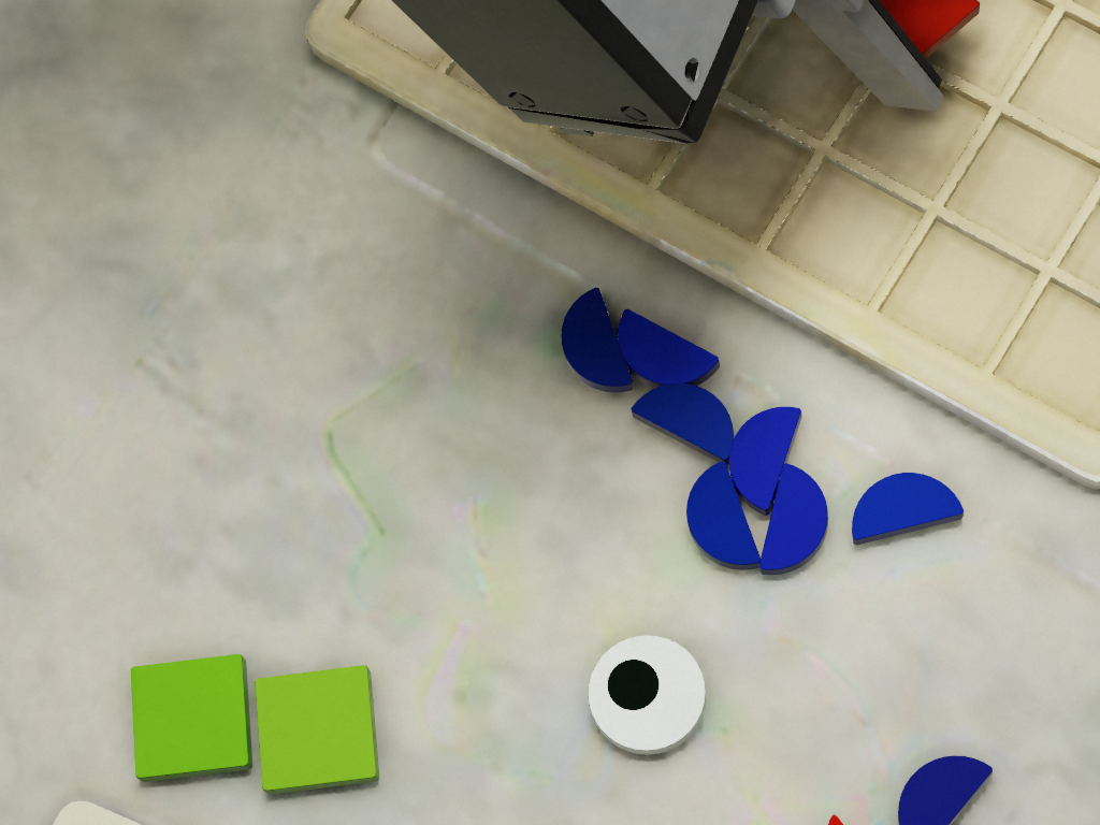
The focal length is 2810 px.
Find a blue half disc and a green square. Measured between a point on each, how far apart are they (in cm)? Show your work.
Blue half disc: at (777, 425), depth ≈ 61.9 cm
Green square: at (330, 733), depth ≈ 60.8 cm
Gap across the image ≈ 11.8 cm
Depth gap = 61.9 - 60.8 = 1.1 cm
Straight-line distance = √(gap across the image² + depth gap²) = √(11.8² + 1.1²) = 11.9 cm
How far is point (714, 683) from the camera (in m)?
0.608
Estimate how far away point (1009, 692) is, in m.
0.600
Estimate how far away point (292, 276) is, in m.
0.649
